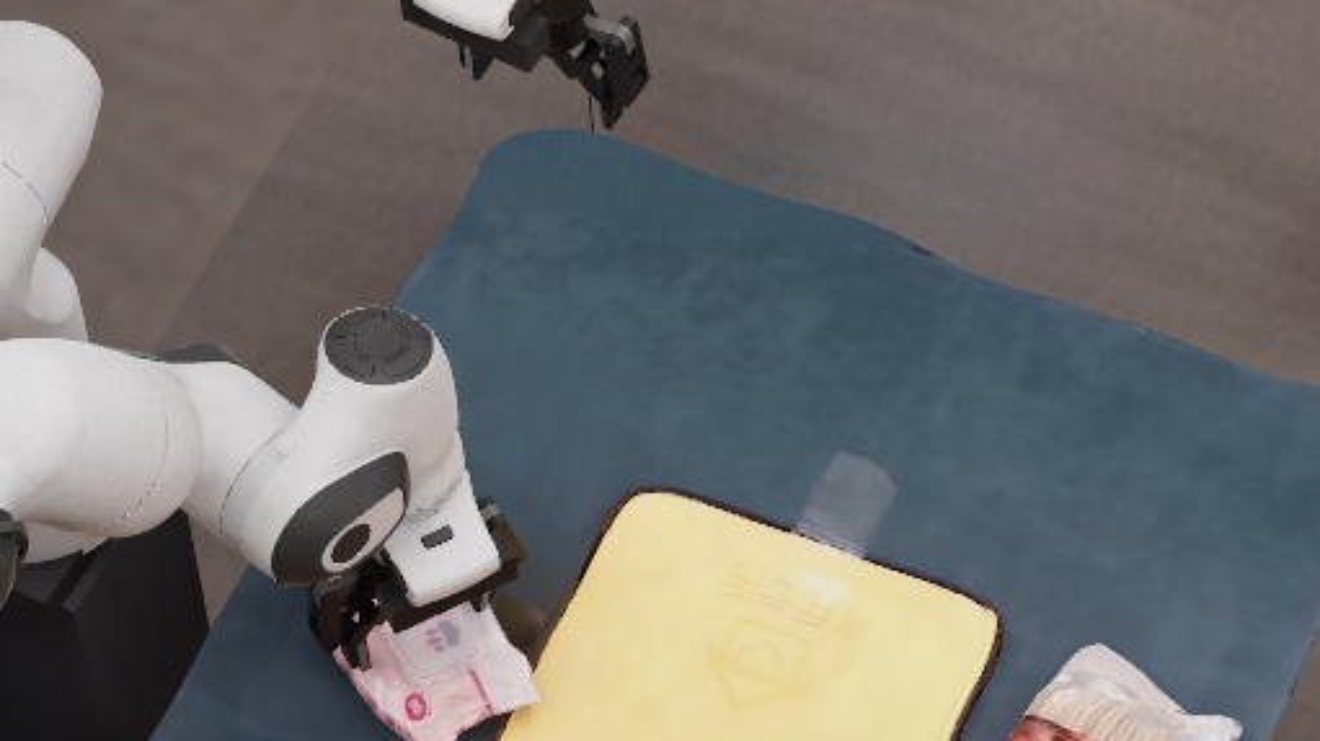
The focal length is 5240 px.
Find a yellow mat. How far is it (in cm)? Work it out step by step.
Position in the image: (794, 724)
Edge pixels: (571, 595), (960, 736)
Size in pixels = √((960 − 571)² + (736 − 595)²) = 414 px
True size ≈ 28.9 cm
Depth = focal length × true size / size in pixels = 5240 × 28.9 / 414 = 365.8 cm
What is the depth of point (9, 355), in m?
2.99
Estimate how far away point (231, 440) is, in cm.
328.7
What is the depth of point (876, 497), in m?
3.66
